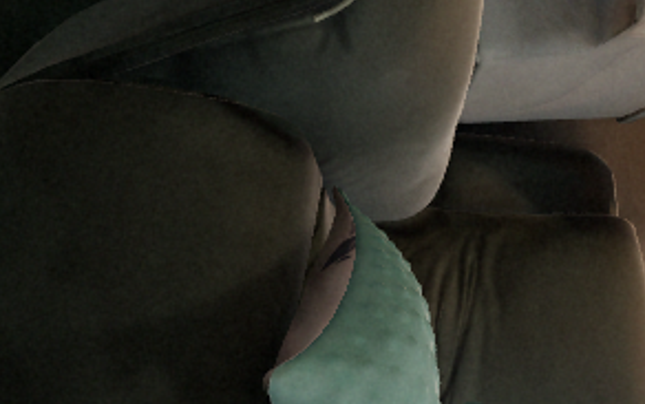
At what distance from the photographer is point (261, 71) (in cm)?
24.9

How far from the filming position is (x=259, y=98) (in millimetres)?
267

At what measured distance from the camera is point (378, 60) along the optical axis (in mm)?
260

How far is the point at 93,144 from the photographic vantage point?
0.22 metres

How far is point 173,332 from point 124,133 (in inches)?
3.79

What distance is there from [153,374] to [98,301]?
40 millimetres

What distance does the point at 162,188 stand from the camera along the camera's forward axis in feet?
0.74

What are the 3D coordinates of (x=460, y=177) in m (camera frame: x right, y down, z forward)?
(0.237, -0.045, 0.822)

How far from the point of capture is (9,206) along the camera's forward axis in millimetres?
212

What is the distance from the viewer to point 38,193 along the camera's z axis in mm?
213

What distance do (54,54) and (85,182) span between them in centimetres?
9.7

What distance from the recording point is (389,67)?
26.8 centimetres

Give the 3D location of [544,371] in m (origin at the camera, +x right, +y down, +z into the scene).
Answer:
(0.320, 0.244, 0.698)

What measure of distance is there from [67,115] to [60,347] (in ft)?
0.35

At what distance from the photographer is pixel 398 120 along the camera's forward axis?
315 mm

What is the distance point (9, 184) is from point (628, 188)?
1.19m

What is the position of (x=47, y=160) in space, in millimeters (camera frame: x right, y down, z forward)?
(-127, -20, 218)
